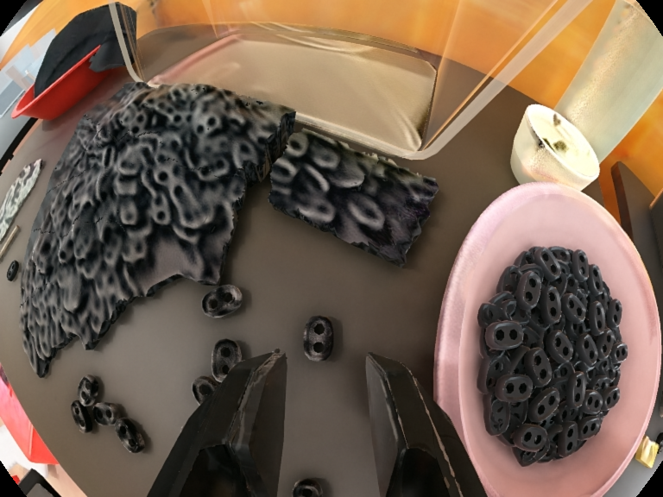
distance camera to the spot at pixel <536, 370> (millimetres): 96
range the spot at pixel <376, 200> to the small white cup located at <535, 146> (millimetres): 113
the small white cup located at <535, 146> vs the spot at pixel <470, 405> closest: spot at pixel <470, 405>
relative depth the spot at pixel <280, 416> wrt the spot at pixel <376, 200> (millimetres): -74
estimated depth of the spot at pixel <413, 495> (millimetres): 33
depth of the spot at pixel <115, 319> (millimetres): 118
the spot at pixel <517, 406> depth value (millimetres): 95
